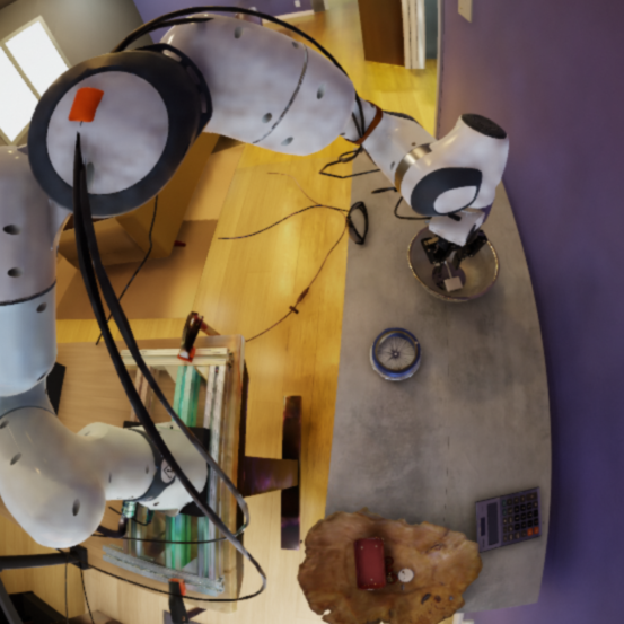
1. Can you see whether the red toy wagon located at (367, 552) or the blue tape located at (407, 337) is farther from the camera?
the blue tape
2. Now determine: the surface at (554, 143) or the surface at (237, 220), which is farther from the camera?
the surface at (237, 220)
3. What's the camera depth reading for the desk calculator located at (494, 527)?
44.5 centimeters
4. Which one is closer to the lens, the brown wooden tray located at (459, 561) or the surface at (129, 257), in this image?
the brown wooden tray located at (459, 561)
